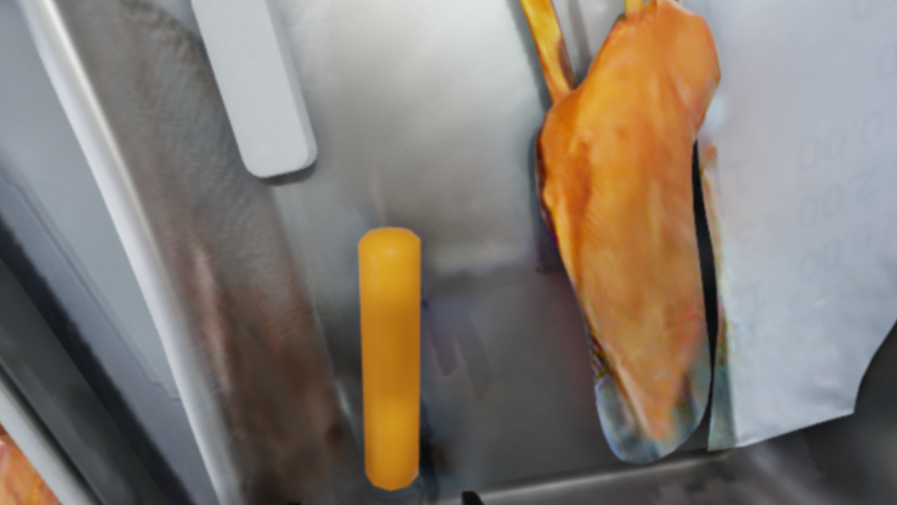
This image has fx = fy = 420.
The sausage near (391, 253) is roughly 0.020m across.
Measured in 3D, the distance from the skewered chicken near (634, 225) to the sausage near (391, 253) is 0.073m.
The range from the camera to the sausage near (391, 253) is 0.127m.
